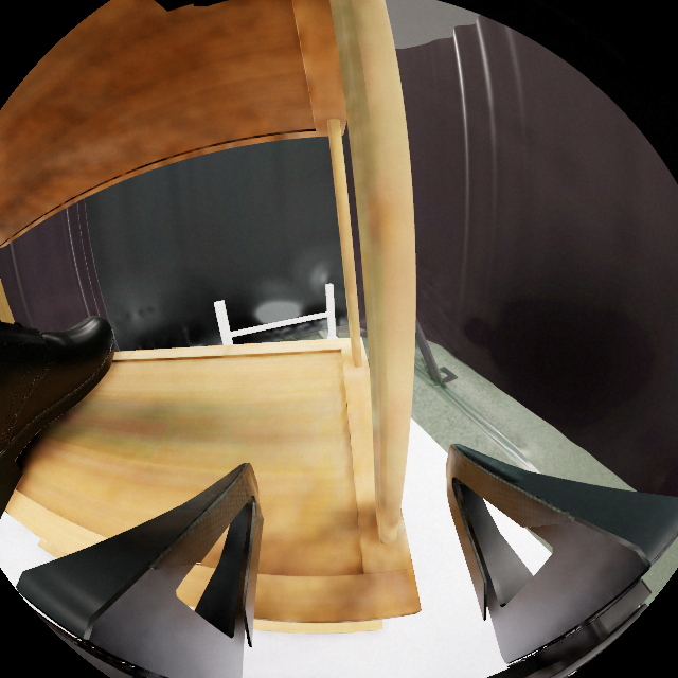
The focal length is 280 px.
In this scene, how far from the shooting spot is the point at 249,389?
0.202 metres

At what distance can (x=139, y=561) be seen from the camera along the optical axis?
0.029 metres

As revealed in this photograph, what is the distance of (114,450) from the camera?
0.138m

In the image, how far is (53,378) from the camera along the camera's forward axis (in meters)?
0.145

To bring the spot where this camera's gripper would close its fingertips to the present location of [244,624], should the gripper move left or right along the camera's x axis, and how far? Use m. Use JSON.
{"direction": "left", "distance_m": 0.033}

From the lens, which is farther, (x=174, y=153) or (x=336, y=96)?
(x=174, y=153)

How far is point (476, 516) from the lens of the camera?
7.1 cm

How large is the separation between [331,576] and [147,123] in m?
0.214

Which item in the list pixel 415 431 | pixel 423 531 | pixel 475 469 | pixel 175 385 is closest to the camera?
pixel 475 469

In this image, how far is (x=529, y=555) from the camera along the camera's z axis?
0.649 ft

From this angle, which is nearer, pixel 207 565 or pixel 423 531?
pixel 207 565

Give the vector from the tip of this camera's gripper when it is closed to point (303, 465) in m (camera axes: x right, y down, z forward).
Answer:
(-0.023, 0.021, 0.051)

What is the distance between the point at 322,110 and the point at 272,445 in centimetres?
19.0

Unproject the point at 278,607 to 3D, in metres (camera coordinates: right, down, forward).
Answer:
(-0.023, 0.101, 0.070)

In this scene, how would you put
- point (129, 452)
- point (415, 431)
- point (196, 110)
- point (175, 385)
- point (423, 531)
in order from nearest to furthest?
point (196, 110), point (129, 452), point (175, 385), point (423, 531), point (415, 431)

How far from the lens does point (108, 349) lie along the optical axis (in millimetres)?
232

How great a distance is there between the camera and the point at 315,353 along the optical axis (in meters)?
0.246

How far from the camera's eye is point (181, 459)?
14.0 cm

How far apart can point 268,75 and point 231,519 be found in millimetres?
147

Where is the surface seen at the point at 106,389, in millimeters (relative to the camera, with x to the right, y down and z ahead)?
(-218, 47, 199)

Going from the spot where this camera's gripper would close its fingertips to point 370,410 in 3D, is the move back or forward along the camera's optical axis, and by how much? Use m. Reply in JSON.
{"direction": "forward", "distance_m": 0.084}

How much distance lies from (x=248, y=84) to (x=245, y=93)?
11 mm

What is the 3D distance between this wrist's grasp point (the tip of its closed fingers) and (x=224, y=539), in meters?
0.073

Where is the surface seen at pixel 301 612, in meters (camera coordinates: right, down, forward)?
(-0.014, 0.101, 0.068)

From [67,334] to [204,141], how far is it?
21.3 centimetres

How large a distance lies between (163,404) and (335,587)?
177 mm
